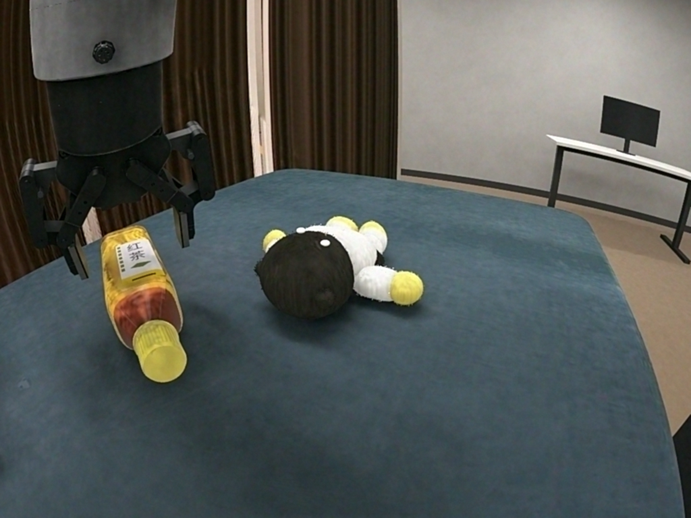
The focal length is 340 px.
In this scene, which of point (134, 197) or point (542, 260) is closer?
point (134, 197)

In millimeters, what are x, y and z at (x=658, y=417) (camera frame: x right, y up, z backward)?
(221, -112, -152)

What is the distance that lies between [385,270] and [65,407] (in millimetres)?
278

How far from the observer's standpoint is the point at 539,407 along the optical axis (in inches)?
7.23

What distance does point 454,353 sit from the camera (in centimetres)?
23.8

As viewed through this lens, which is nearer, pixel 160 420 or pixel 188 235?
pixel 160 420

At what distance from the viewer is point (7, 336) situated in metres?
0.22

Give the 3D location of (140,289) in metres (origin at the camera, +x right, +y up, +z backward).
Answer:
(-0.146, -0.021, -0.214)

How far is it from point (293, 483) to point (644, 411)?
0.782 ft

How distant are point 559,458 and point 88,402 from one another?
30.4 cm

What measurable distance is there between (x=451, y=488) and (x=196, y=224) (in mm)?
471

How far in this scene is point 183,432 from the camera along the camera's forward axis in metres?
0.17

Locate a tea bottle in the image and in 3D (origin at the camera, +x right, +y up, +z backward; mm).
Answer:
(136, 288), at (-149, -21, -213)

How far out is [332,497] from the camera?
5.57 inches

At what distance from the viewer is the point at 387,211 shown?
526 mm

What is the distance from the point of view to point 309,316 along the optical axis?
25.7 cm

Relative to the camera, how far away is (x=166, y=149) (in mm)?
202

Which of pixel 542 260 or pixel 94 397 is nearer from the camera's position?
pixel 94 397
